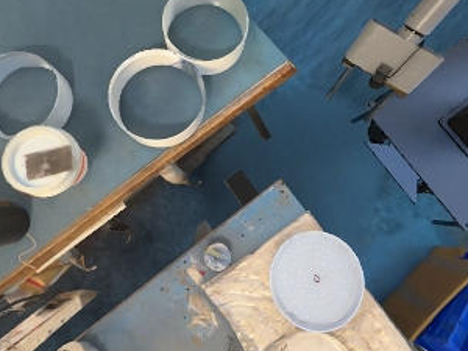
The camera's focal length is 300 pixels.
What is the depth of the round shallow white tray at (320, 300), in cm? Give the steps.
Physical span ≈ 17.9 cm
Opposite edges: (283, 315), (349, 248)
Span in pixels = √((349 − 283)² + (315 − 248)²) = 94 px
Depth = focal length × physical span ÷ span in pixels = 300 × 17.9 ÷ 94 = 57.1 cm
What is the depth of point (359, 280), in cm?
57.3
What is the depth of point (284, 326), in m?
0.58
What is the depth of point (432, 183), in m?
1.14
